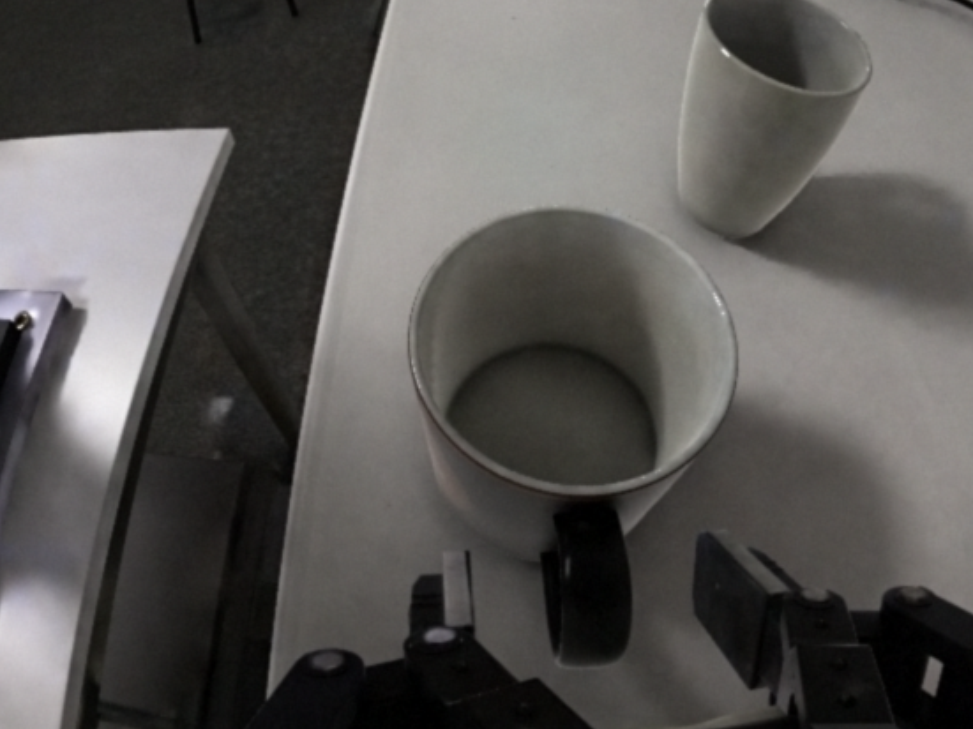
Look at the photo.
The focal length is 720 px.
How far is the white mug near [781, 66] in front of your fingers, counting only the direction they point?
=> 5.6 inches
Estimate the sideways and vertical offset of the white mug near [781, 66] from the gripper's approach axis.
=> right: 4.6 inches / up: 6.4 inches
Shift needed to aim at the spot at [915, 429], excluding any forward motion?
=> right: 6.8 inches / up: 0.1 inches
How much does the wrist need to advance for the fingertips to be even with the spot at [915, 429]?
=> 4.2 inches
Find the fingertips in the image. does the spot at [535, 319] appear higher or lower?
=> higher
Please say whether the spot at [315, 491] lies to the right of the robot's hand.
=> no
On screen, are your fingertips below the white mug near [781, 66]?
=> yes
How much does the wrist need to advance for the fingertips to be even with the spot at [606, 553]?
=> 0.4 inches
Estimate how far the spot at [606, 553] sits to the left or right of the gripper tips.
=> right: 0.3 inches
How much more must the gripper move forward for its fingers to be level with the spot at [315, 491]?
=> 4.1 inches
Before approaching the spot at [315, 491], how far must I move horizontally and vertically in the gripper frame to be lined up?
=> left: 3.2 inches / down: 0.6 inches
